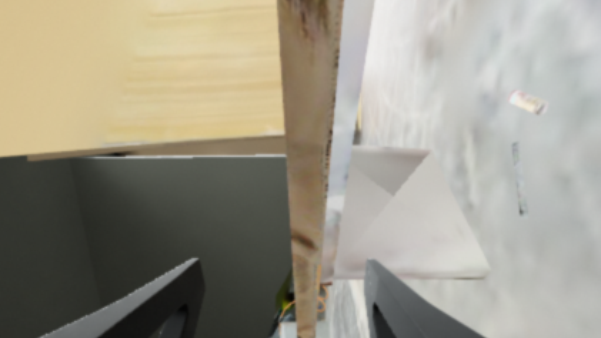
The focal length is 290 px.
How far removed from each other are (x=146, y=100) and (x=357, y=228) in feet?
3.231

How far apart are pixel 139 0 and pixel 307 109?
1.220m

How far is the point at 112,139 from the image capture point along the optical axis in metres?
1.060

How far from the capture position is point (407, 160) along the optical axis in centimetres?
45.0

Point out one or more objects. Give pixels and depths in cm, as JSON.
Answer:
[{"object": "light yellow wooden furniture", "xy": [320, 0], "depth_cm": 8.5}, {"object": "cigarette butt", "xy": [540, 106], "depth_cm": 25.0}, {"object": "dark scrap strip", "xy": [517, 147], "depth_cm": 28.1}]

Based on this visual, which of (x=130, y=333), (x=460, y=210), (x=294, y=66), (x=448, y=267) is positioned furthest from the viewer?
(x=460, y=210)

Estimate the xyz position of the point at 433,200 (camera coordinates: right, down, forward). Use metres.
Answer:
(0.183, 0.045, 0.391)

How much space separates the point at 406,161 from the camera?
448 millimetres

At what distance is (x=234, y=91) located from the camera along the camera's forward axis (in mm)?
1072

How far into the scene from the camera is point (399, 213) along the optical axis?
1.217 ft

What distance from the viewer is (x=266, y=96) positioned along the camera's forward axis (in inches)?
42.25

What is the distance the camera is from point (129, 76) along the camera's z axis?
1060mm

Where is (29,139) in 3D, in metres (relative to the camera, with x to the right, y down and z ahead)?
(-0.910, -0.094, 1.031)

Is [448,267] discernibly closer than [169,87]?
Yes

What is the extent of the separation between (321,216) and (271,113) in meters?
0.960

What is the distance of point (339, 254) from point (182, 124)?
91.6 centimetres

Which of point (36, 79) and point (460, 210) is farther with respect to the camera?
point (36, 79)

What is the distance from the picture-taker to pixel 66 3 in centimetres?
105.0
